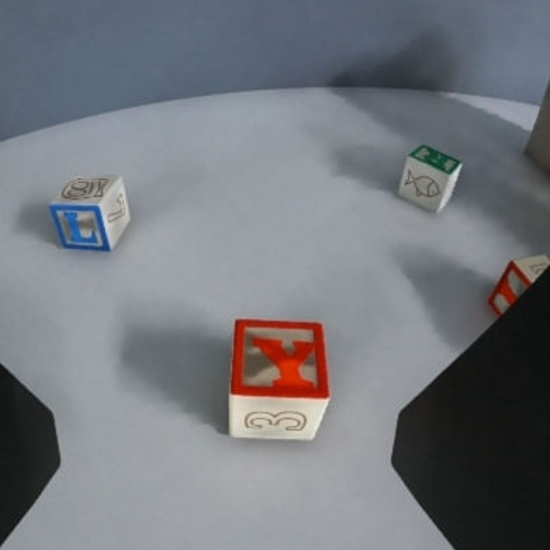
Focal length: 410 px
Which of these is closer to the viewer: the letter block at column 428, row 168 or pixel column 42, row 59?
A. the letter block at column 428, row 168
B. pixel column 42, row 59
A.
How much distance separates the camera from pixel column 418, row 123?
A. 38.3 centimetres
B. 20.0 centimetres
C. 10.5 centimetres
A.
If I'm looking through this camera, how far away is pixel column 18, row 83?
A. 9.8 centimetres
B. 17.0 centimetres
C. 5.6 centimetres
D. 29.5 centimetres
D.
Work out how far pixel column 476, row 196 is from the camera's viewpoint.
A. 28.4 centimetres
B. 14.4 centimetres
A.
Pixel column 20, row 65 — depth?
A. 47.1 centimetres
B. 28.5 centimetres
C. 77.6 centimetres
B.
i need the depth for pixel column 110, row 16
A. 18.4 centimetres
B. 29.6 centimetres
B.
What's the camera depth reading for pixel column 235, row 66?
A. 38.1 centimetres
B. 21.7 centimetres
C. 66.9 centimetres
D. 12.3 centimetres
A.
